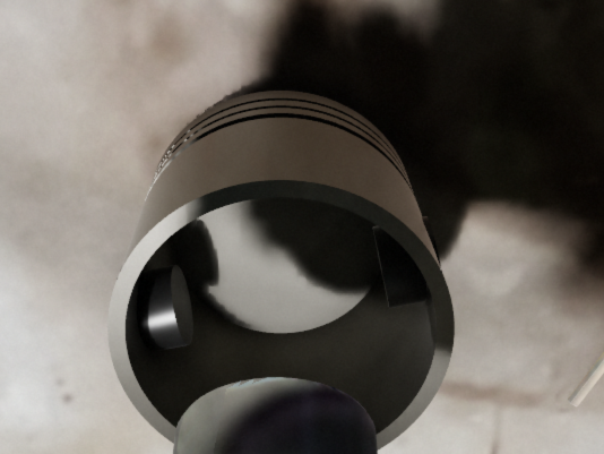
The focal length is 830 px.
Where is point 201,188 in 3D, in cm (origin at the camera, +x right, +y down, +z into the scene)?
(-1.7, -0.6, 14.0)

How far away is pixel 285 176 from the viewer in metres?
0.137

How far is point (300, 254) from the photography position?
185 millimetres

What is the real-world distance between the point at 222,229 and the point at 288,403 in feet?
0.238

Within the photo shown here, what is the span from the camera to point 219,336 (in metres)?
0.186

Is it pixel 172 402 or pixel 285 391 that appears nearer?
pixel 285 391

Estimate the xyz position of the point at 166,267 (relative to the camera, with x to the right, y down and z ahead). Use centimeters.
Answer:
(-2.7, 0.8, 16.5)

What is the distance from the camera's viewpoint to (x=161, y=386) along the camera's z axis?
16.2cm

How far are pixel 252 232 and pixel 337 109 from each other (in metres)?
0.033

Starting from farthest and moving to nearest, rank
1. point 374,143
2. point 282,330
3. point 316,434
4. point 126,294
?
point 282,330 → point 374,143 → point 126,294 → point 316,434

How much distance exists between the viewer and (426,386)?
155mm

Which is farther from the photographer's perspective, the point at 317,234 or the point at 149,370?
the point at 317,234

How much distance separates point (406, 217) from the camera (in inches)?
5.68

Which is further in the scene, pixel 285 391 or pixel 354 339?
pixel 354 339

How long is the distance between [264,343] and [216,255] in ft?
0.076

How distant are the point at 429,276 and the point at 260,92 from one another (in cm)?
6.0

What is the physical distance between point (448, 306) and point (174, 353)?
5.9 cm

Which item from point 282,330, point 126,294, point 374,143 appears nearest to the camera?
point 126,294

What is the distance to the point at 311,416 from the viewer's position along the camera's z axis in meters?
0.113

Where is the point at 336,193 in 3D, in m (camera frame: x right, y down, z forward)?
(0.006, -0.006, 0.137)

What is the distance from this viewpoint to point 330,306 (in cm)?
19.0

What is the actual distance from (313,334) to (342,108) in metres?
0.051

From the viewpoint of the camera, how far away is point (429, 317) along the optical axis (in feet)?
0.516
